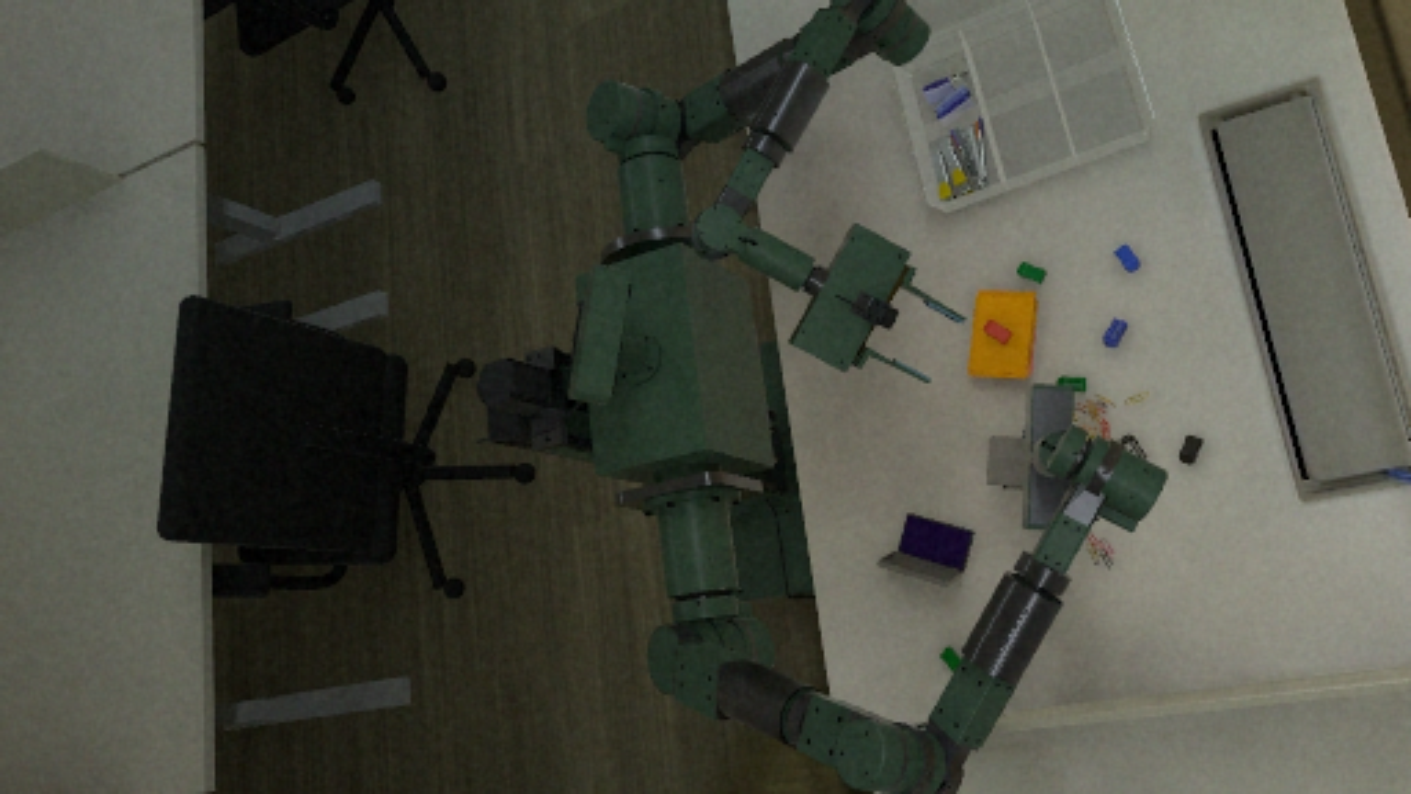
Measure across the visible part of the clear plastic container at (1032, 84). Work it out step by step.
Real span ≈ 30.2 cm
Edge pixels: (907, 131), (1132, 50)
Span in pixels = sqrt((1132 - 907)^2 + (131 - 50)^2) = 239 px
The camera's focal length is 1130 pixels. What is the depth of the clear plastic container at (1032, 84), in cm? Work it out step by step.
Distance from the camera = focal length * real span / span in pixels = 1130 * 30.2 / 239 = 142.8 cm
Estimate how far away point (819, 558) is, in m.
1.57
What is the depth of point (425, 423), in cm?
288.4
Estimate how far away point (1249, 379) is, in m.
1.35
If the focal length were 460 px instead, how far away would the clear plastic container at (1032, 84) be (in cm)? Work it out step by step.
Distance from the camera = focal length * real span / span in pixels = 460 * 30.2 / 239 = 58.1 cm
